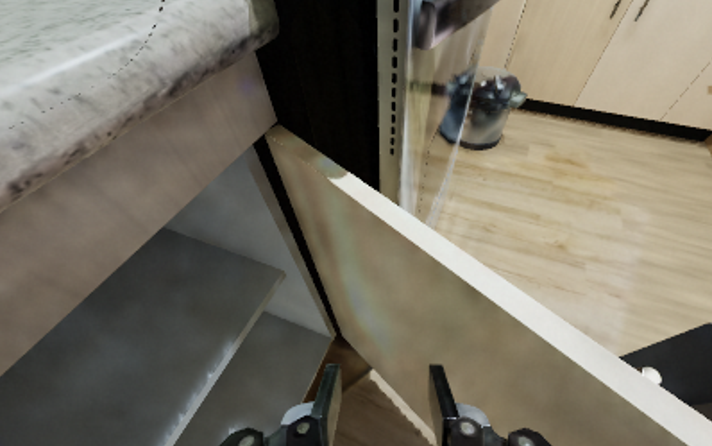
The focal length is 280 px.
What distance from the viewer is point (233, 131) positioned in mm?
255

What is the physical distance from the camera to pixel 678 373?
24.6cm

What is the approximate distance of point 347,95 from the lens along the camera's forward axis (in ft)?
0.812

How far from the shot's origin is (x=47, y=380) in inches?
16.58

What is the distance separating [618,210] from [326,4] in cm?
147.3

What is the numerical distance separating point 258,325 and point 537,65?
69.04 inches

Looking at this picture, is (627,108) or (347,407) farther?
(627,108)

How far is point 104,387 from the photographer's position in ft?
1.330

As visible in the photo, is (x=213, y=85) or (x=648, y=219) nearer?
(x=213, y=85)

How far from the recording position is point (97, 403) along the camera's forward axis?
392 millimetres

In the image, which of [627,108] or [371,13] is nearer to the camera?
[371,13]

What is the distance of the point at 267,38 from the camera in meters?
0.223

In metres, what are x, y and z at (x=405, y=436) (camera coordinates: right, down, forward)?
(0.138, 0.575, 0.676)

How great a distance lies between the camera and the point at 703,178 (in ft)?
3.858

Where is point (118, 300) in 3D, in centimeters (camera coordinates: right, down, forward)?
(-38.9, 13.5, 49.8)

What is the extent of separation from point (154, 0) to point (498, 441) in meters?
0.267

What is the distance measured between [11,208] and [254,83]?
0.178 meters
